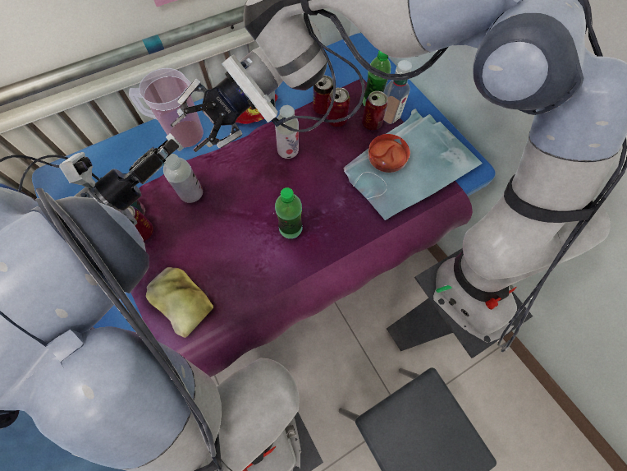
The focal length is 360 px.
[request] the depth at the stool located at (x=425, y=417), in centimeters?
[reply] 110.6 cm.
[request] the depth at the translucent white bottle located at (x=187, y=186), in centimeters?
[reply] 94.9 cm.
[request] the depth at the pale blue-grey bag located at (x=448, y=157), in centimeters?
[reply] 107.9 cm.
[request] the depth at the spot at pixel (x=427, y=388), in centimeters?
[reply] 113.6 cm.
[request] the depth at the shallow round orange container located at (x=381, y=151), in centimeters?
[reply] 106.8 cm.
